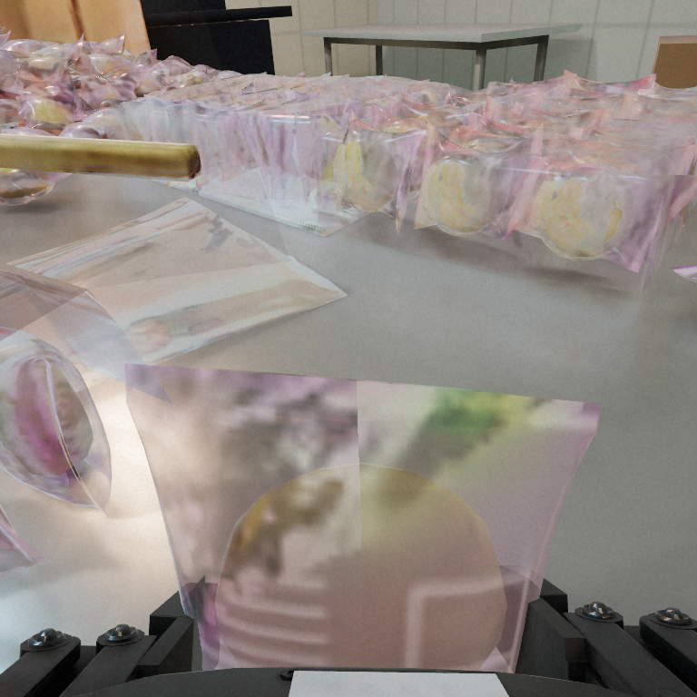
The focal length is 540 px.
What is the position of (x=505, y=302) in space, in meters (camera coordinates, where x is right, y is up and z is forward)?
(0.095, 0.028, 0.324)

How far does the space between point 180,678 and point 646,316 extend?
0.315 m

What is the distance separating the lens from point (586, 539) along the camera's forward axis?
0.598ft

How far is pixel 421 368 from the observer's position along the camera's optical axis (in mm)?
271

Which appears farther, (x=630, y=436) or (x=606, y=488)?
(x=630, y=436)

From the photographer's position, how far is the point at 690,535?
0.181 meters

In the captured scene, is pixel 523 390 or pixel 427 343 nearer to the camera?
pixel 523 390

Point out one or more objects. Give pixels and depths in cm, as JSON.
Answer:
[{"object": "standing cake packet", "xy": [40, 384], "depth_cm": 17.0}]

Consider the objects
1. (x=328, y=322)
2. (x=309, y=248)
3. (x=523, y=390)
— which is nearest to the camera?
(x=523, y=390)

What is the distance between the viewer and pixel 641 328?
0.291m

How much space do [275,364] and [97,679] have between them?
0.216 m

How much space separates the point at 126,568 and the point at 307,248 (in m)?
0.279

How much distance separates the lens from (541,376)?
0.260 meters

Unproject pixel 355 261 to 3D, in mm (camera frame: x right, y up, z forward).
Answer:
(5, 62, 386)

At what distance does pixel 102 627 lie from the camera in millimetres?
165

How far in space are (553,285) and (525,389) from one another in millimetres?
115

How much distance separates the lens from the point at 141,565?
183 millimetres

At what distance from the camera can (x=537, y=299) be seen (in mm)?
326
